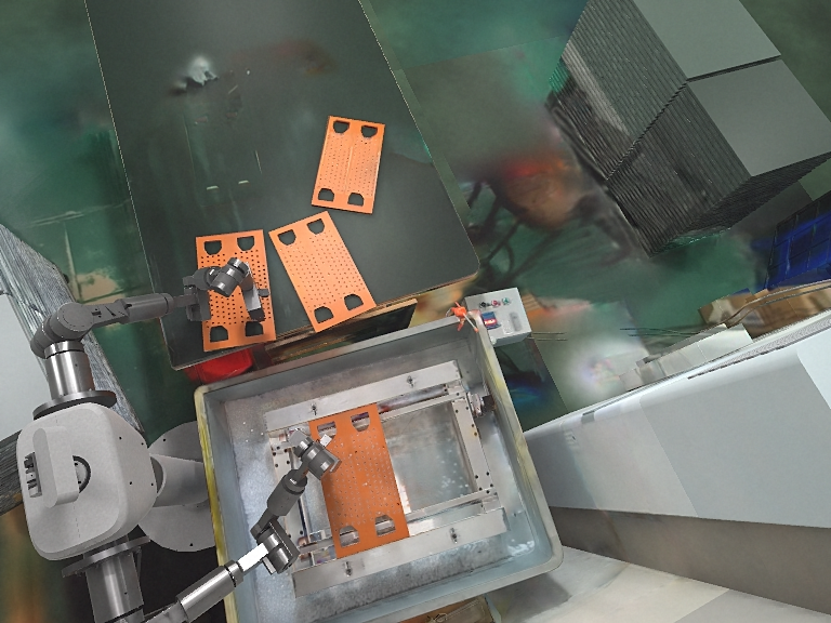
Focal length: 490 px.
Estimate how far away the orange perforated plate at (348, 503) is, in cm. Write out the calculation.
Actual size ~ 44.4 cm
Opposite edges: (339, 413), (373, 547)
Apparent size = sqrt((373 - 339)**2 + (547 - 413)**2) = 138 px
Distance from the camera = focal length * actual size / apparent size = 490 * 44.4 / 138 = 157.7 cm
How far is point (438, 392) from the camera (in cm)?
184.1
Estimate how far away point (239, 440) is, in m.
1.80
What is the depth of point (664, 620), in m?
1.19
